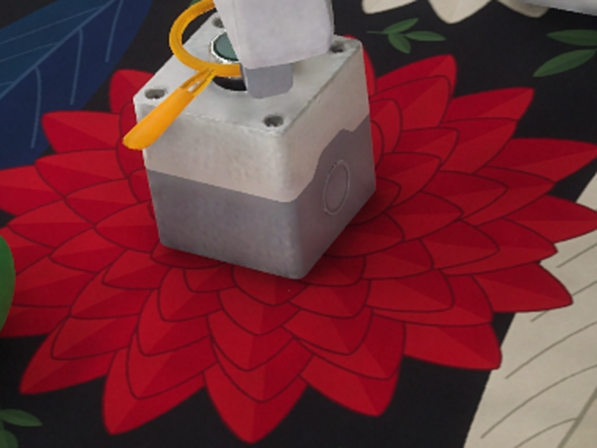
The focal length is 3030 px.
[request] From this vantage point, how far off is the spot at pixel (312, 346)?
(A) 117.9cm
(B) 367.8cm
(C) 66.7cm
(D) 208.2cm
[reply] (A)
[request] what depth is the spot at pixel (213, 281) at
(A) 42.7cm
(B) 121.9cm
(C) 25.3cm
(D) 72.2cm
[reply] (B)
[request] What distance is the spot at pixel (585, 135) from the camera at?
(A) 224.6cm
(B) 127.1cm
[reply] (B)
